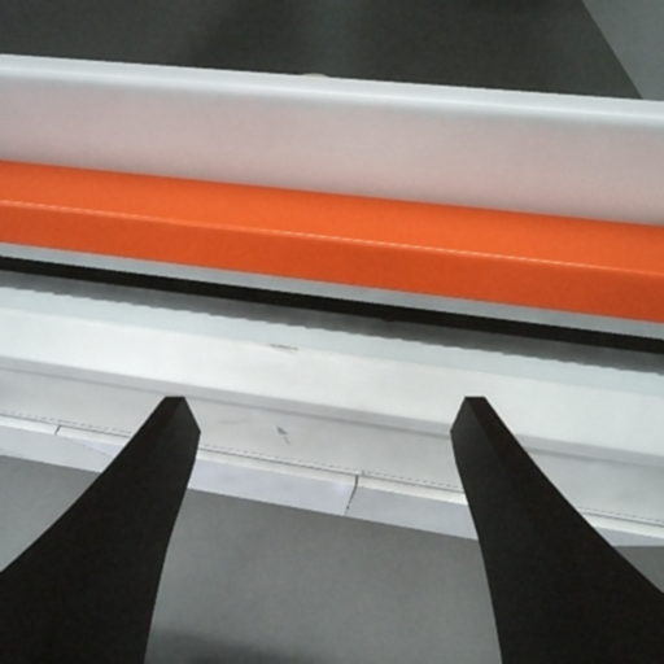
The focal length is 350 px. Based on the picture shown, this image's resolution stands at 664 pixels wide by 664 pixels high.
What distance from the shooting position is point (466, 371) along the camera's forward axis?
0.191 m

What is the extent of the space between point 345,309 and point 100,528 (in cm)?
17.3

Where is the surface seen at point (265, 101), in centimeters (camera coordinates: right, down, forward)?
(-2.1, -7.2, 10.8)

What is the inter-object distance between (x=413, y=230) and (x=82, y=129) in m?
0.125

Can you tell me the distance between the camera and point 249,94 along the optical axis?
107mm

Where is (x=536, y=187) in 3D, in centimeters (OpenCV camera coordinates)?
(6.9, -4.9, 11.8)

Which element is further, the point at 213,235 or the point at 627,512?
the point at 627,512

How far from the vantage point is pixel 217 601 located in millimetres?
830

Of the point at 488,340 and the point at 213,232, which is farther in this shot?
the point at 488,340

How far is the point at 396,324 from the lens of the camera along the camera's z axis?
0.679 feet

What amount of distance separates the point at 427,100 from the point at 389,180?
2.7 cm

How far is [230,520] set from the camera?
91.8cm

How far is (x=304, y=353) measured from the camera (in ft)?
0.653

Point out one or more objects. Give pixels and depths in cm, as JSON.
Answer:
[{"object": "cabinet door", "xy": [435, 502], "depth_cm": 41.4}]

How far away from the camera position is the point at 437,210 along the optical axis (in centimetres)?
12.7

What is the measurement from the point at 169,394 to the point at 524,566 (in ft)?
0.779

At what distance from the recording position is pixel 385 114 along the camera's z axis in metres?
0.106

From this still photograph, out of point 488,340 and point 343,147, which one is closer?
point 343,147
